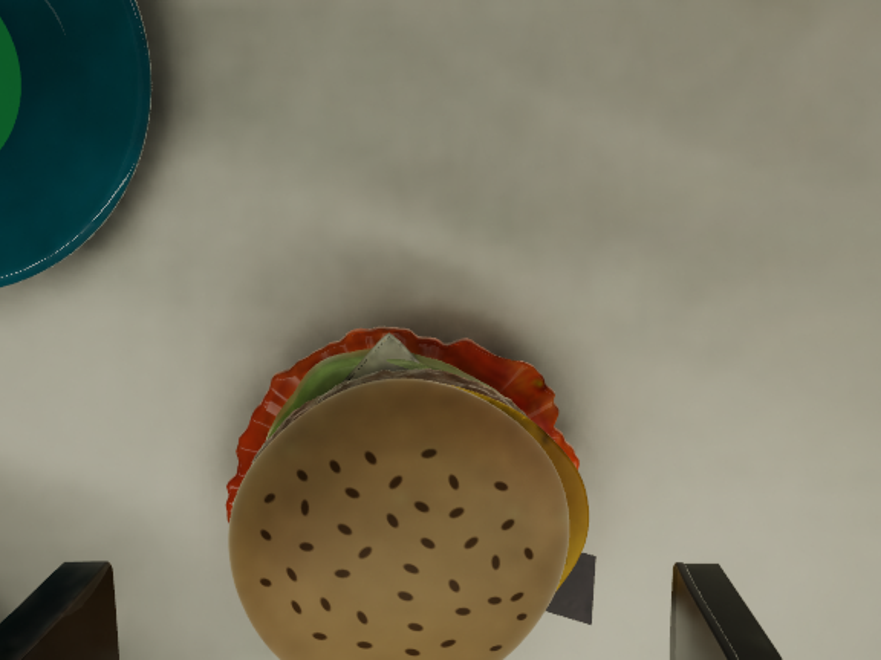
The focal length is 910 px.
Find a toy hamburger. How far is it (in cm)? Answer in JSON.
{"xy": [450, 537], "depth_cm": 16.6}
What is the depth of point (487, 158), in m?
0.22
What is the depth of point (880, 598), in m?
0.24
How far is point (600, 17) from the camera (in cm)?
21.1
